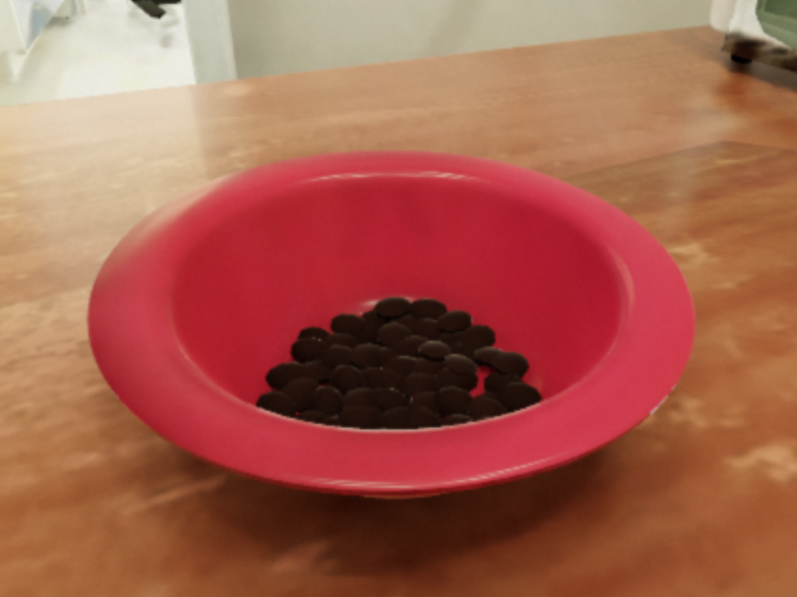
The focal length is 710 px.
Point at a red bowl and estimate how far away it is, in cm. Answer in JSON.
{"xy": [560, 296], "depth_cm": 22.5}
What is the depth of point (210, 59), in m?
1.640
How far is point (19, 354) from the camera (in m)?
0.229
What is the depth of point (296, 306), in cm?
23.7
